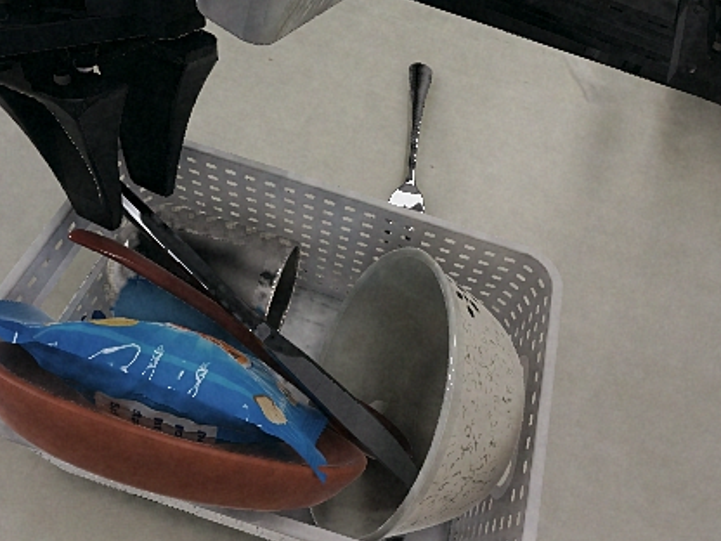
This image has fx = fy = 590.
The silver metal knife @ [404, 469] and the silver metal fork @ [418, 75] are 31.0cm apart.
The distance from the camera to point [283, 342] is 26.8cm.
In camera coordinates, the silver metal knife @ [404, 469] has a depth of 26.9cm.
Of the brown wooden spoon @ [99, 247] and the silver metal fork @ [418, 75], the shallower in depth is the brown wooden spoon.
